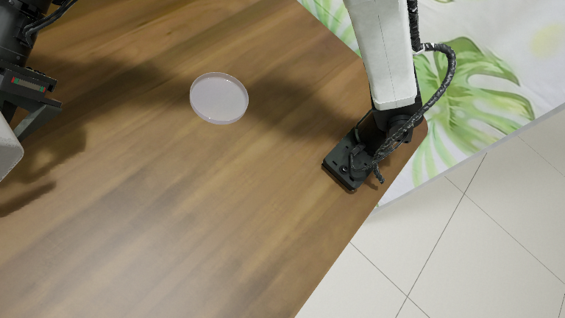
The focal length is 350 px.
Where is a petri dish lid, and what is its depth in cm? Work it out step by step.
Pixel: (227, 107)
Edge pixels: (189, 98), (248, 98)
Apparent size = 248 - 189 = 59 px
Actual size: about 9.2 cm
Depth = focal length * actual size / apparent size = 350 * 9.2 / 59 = 54.6 cm
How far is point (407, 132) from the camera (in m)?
0.48
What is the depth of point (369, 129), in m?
0.54
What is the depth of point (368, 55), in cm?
38.1
